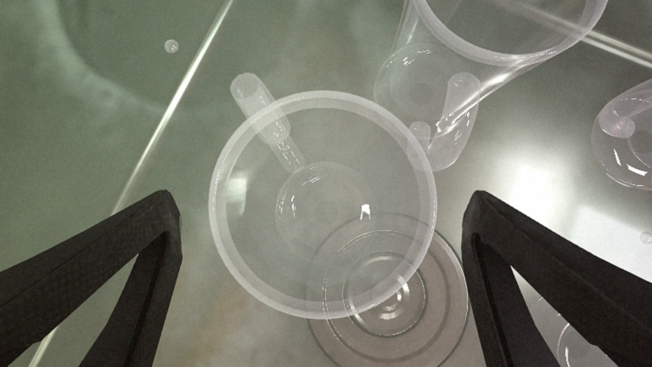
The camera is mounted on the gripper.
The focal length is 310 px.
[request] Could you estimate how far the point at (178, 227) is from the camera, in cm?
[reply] 9.7 cm.
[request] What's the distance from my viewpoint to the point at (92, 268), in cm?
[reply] 6.2 cm.
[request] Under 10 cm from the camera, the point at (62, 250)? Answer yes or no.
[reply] Yes.
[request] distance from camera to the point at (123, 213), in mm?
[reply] 77 mm.
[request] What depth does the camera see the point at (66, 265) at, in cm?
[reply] 5.6 cm.
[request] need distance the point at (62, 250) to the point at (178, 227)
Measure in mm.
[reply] 37 mm.
